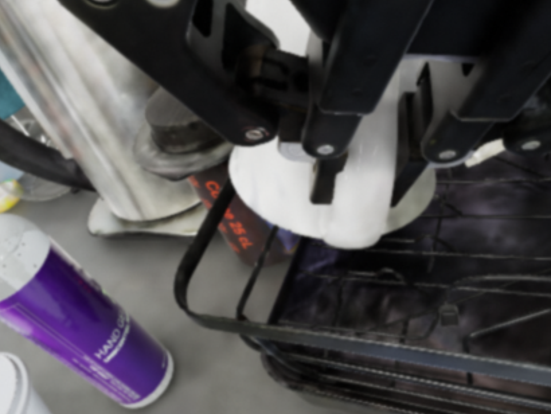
Is the gap between the fingertips and the purple pump bottle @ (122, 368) smaller than 3.4 in? no
